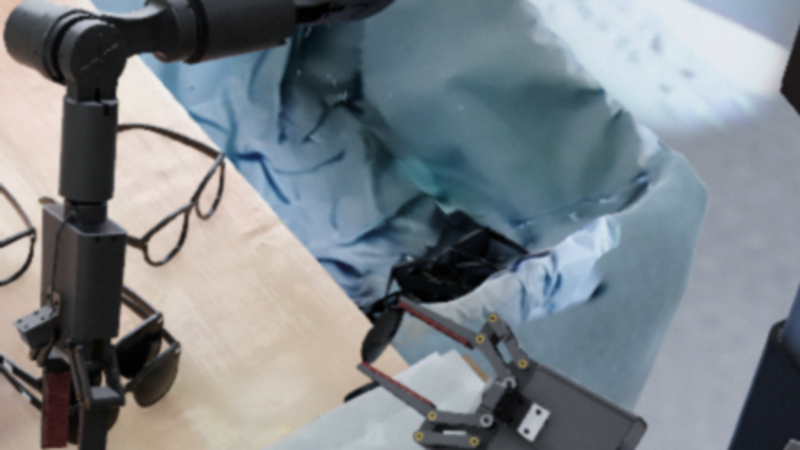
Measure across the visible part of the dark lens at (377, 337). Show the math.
Physical size: about 5.3 cm
Endpoints: (363, 360), (399, 305)
Size in pixels = sqrt((399 - 363)^2 + (360 - 305)^2) = 66 px
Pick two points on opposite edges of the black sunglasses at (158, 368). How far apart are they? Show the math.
Physical size: about 7.0 cm
Endpoints: (136, 402), (178, 341)
Size in pixels = sqrt((178 - 136)^2 + (402 - 341)^2) = 74 px
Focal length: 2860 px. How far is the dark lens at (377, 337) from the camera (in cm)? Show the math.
Distance from the camera = focal length * physical size / size in pixels = 2860 * 5.3 / 66 = 229.7 cm
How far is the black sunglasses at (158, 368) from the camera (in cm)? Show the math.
Distance from the camera = focal length * physical size / size in pixels = 2860 * 7.0 / 74 = 270.5 cm
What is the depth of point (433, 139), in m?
3.334
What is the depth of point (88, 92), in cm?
237.5
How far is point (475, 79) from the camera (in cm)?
323.6
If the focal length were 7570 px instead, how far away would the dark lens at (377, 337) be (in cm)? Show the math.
Distance from the camera = focal length * physical size / size in pixels = 7570 * 5.3 / 66 = 607.9 cm
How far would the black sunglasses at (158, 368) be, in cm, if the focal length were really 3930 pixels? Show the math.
Distance from the camera = focal length * physical size / size in pixels = 3930 * 7.0 / 74 = 371.8 cm
